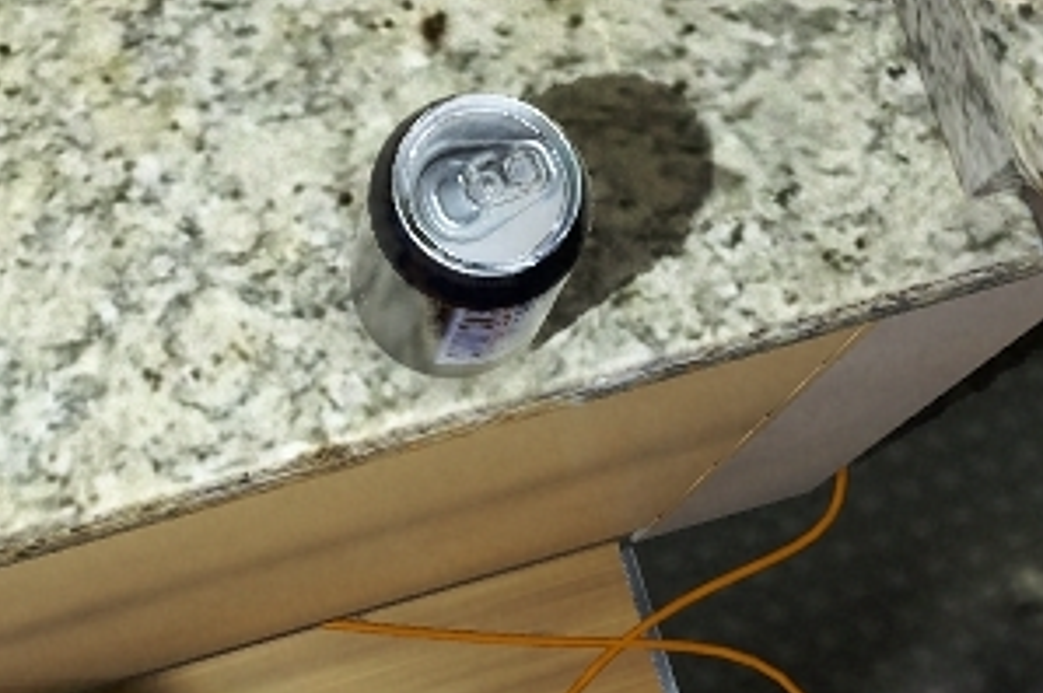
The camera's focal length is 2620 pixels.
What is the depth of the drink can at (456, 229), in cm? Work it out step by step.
Actual size ≈ 6.3 cm
Edges: (367, 185), (562, 283)
Size in the image = √((562 − 367)² + (283 − 185)²) = 218 px
Depth = focal length × actual size / size in the image = 2620 × 6.3 / 218 = 75.7 cm
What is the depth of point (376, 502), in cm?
115.4
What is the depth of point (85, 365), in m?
0.847
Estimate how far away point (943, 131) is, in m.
0.891
